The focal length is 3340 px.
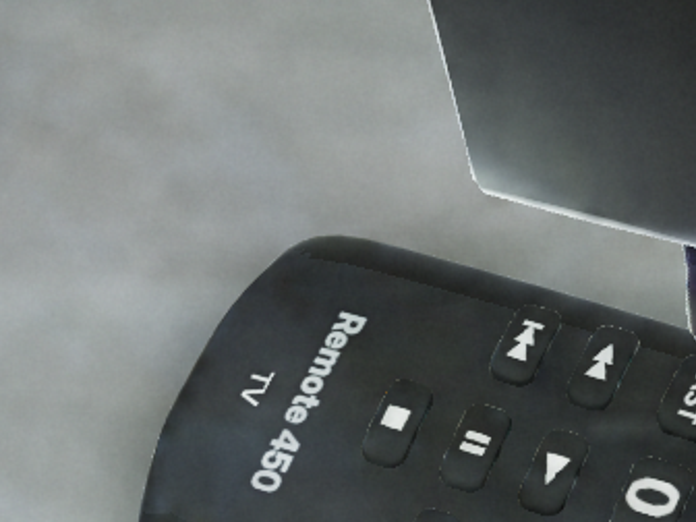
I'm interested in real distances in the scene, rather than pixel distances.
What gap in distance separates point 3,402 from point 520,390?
77 millimetres

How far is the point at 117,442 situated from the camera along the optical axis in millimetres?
421

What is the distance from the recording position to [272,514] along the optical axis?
1.249ft

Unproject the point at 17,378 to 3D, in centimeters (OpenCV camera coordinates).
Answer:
(-4.2, 1.5, 42.9)

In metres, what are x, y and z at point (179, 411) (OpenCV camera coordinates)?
(-0.020, 0.018, 0.391)

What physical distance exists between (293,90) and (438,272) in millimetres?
64

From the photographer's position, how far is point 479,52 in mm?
223

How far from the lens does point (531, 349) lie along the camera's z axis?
0.386 metres

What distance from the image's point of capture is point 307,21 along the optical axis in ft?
1.514

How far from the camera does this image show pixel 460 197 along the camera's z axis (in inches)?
17.27

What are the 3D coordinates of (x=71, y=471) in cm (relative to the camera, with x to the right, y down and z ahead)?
(-3.5, 2.6, 41.9)

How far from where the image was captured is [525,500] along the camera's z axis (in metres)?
0.375

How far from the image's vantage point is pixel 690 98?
0.216 m

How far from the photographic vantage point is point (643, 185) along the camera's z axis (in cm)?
22.8
